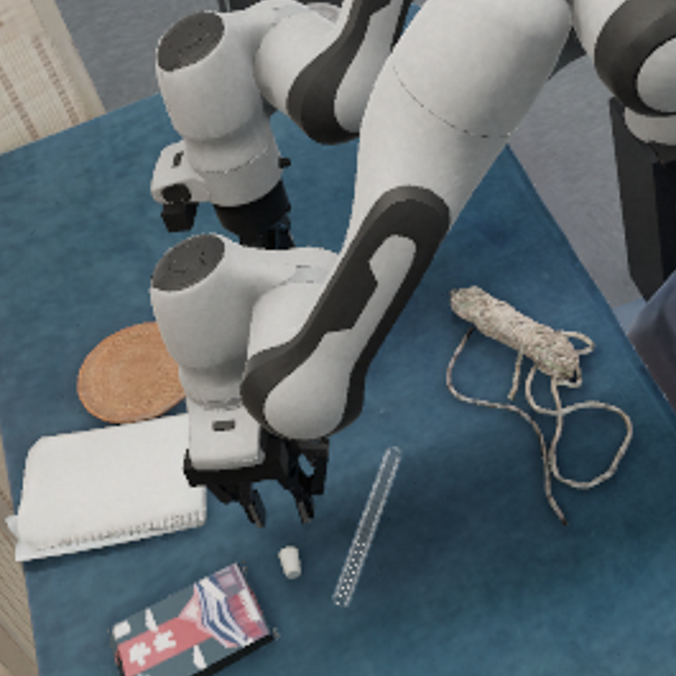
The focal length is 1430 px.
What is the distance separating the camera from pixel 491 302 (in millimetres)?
1603

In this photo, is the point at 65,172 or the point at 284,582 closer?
the point at 284,582

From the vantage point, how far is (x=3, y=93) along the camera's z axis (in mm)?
2031

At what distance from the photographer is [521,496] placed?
146.8 centimetres

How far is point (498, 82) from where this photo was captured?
101.1cm

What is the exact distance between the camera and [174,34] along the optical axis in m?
1.315

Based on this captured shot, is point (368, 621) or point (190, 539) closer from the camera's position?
point (368, 621)

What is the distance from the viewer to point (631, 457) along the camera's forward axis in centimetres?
146.9

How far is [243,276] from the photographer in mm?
1194

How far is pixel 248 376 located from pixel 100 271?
0.747 m

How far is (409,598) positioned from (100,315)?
59.7 centimetres

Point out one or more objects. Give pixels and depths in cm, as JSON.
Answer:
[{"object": "glass test tube", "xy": [371, 521], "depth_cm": 146.7}, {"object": "white spiral notebook", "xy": [67, 488], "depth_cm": 158.6}]

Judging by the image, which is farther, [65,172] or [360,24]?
[65,172]

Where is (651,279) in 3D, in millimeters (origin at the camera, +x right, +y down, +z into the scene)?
(425, -80, 1958)

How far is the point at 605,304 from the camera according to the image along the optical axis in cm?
161.2

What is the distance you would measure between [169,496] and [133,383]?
0.609 ft

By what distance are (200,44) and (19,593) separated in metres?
1.223

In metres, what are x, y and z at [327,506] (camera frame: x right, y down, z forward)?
(-0.011, 0.178, 1.515)
